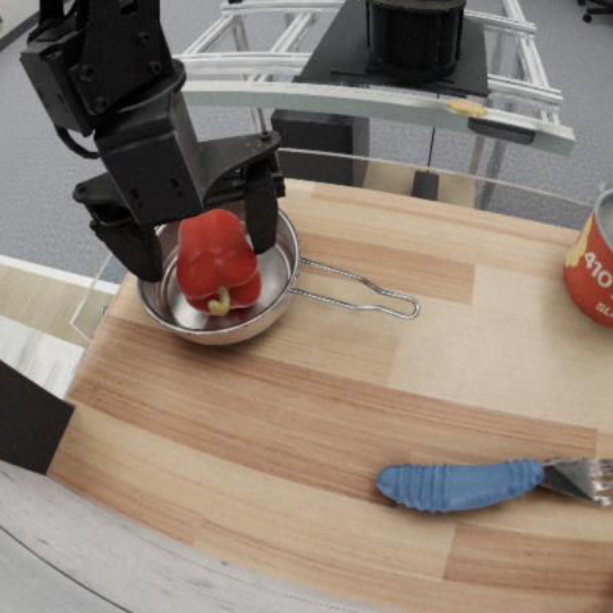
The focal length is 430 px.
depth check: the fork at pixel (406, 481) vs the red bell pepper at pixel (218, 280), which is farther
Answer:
red bell pepper
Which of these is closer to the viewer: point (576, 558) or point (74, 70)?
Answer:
point (74, 70)
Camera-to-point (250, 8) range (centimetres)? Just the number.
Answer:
53.1
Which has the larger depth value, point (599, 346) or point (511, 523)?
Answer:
point (599, 346)
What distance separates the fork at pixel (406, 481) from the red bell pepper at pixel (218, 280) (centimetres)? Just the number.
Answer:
13.7
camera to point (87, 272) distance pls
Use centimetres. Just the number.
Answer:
106.0
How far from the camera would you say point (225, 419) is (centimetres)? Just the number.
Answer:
21.9
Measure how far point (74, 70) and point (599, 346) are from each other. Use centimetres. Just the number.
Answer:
28.9
